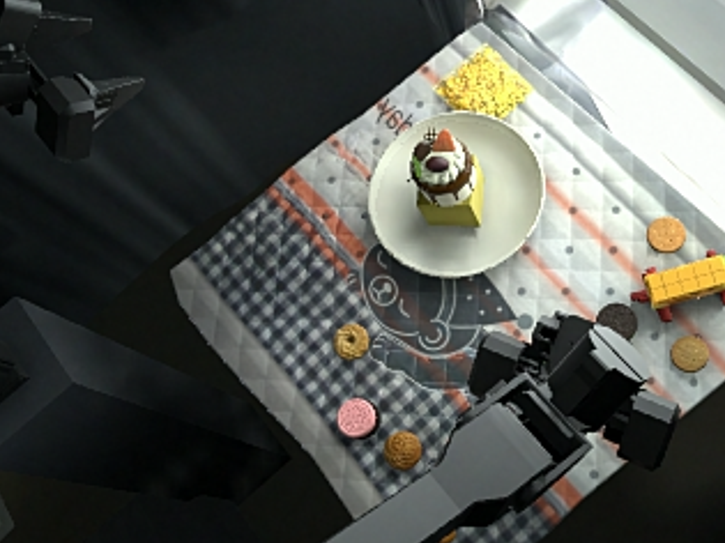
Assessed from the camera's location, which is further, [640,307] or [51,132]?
[640,307]

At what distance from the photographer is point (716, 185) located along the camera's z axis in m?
0.980

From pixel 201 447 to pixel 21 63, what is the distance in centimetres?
81.6

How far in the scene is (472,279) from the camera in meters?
0.991

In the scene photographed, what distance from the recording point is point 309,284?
1.040 meters

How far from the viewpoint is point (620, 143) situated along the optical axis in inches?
39.15

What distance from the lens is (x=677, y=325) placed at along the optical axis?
91.8cm

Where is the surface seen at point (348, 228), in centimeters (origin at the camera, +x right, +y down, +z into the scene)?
(-1.5, -4.8, 104.8)

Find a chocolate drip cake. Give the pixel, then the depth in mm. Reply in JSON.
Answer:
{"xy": [449, 162], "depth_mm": 911}

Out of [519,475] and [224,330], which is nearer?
[519,475]

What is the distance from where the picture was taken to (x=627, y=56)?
1.054 meters

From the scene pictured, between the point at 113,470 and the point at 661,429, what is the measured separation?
81.8 centimetres

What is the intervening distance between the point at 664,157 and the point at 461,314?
0.290 m

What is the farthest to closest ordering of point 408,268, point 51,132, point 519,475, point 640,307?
1. point 408,268
2. point 640,307
3. point 51,132
4. point 519,475

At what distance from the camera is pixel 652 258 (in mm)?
946

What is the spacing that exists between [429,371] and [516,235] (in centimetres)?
17.2

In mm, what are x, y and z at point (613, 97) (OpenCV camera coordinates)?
(290, -201, 1043)

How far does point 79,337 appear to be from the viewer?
1.226m

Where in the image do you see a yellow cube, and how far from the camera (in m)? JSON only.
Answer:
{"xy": [468, 208], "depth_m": 0.956}
